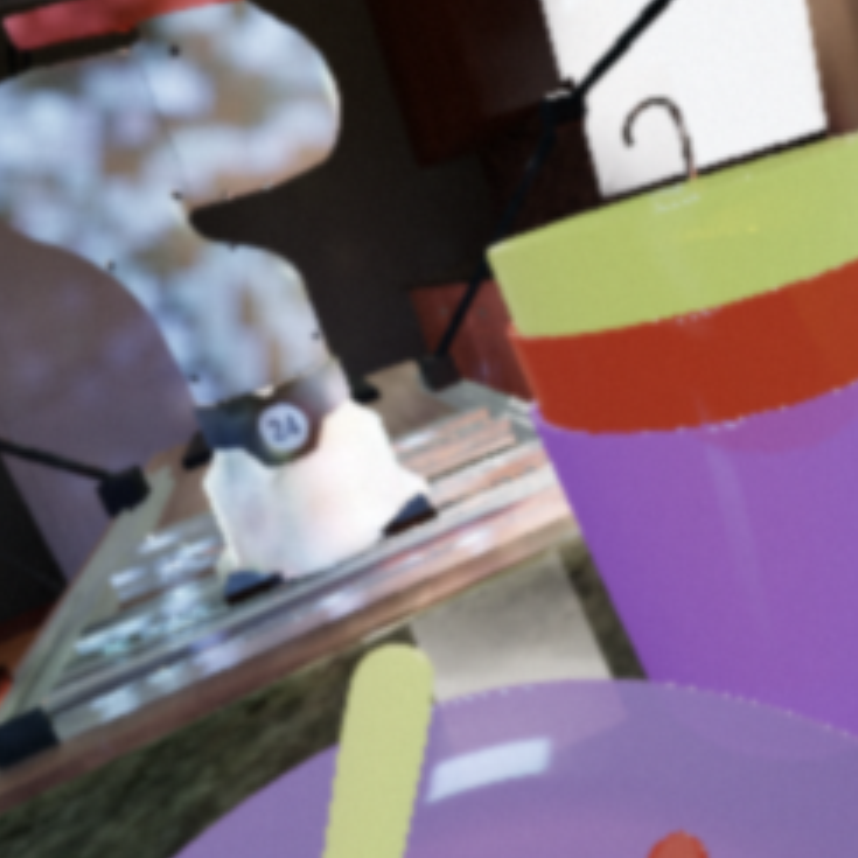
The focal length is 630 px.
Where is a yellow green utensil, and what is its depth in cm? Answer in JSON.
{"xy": [376, 803], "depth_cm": 12.5}
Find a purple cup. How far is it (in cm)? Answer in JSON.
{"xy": [779, 537], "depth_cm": 10.9}
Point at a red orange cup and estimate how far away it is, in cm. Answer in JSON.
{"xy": [796, 334], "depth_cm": 9.8}
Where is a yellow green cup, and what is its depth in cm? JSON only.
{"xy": [548, 288], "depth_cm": 11.3}
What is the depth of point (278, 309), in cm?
46.1
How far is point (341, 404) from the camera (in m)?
0.495
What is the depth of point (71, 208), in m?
0.409
